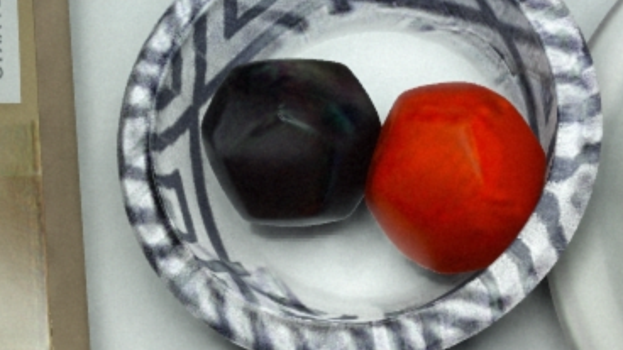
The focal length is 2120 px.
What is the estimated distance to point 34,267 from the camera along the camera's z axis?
2.131 feet

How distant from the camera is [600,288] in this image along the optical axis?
64.6cm

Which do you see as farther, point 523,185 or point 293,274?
point 293,274

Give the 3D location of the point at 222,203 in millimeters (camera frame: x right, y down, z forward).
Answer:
(-29, 9, 691)

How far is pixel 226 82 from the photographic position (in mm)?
663

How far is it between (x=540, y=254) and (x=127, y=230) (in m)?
0.145

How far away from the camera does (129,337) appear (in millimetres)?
687

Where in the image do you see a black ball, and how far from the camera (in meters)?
(314, 161), 0.644 meters

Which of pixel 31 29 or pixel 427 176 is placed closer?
pixel 427 176

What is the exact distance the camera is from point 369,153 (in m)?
0.656

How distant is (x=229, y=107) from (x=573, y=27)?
0.357ft

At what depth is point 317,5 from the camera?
2.297ft

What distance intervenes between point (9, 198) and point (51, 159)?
0.086ft

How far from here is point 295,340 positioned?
0.638 metres

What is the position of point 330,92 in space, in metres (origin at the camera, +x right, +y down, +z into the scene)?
(0.006, -0.025, 0.649)

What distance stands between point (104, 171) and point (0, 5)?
0.224 feet

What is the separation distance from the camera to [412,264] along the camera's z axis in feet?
2.217

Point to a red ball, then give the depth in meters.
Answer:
[481, 158], 0.629 meters
